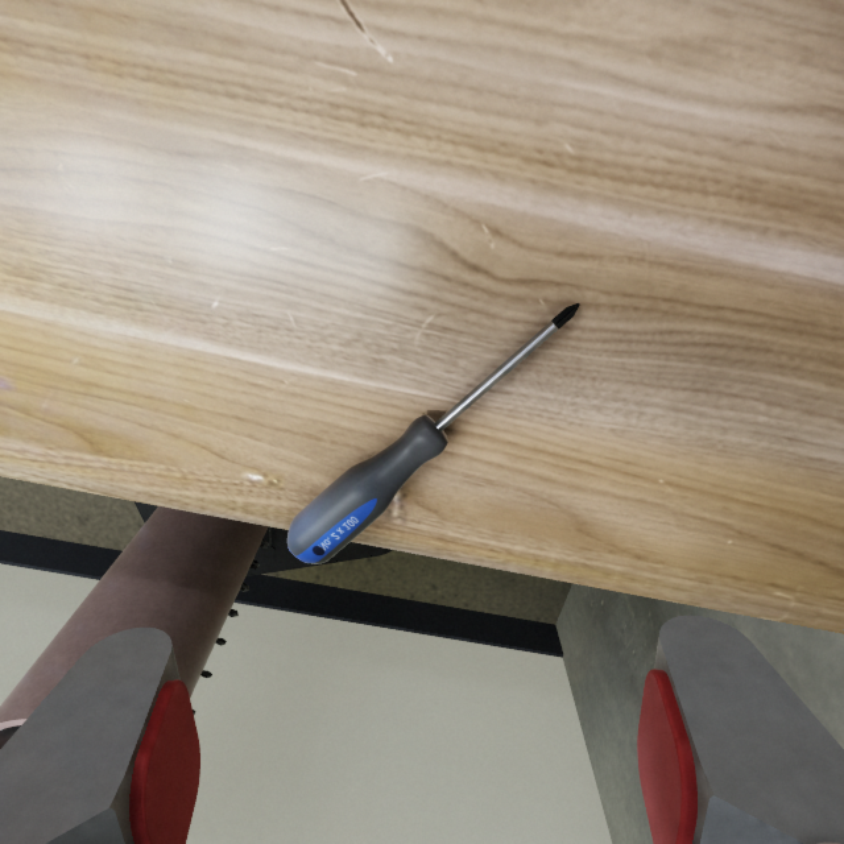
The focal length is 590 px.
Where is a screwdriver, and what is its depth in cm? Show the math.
Location: (335, 507)
Opposite edges: (292, 554), (580, 303)
Size in pixels = sqrt((580 - 292)^2 + (554 - 303)^2) = 382 px
Actual size ≈ 20.8 cm
Distance = focal length * actual size / size in pixels = 590 * 20.8 / 382 = 32.1 cm
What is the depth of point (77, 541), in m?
1.46
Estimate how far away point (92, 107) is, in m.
0.27
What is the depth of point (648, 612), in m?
1.09
